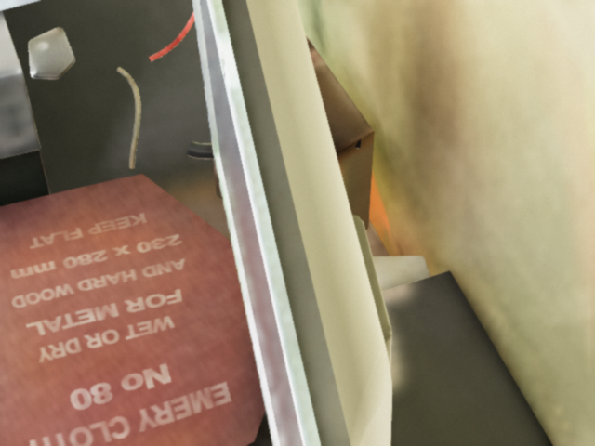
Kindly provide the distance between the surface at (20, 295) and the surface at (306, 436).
538 millimetres
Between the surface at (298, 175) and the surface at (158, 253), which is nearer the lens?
The surface at (298, 175)
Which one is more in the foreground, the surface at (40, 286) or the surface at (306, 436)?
The surface at (306, 436)
